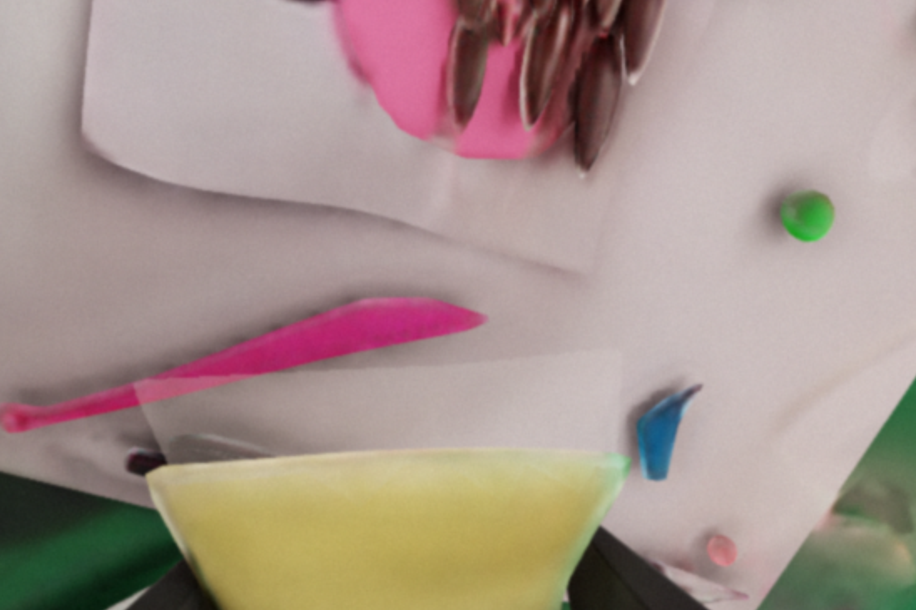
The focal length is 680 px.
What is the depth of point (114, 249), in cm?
14.0
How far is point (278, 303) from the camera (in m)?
0.145
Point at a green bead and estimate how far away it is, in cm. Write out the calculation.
Position in the image: (806, 211)
Edges: (788, 195), (827, 233)
Span in pixels = √((827 - 788)² + (233 - 195)²) = 54 px
Real span ≈ 1.0 cm
Distance = focal length × real span / span in pixels = 680 × 1.0 / 54 = 12.6 cm
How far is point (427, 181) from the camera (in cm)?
13.2
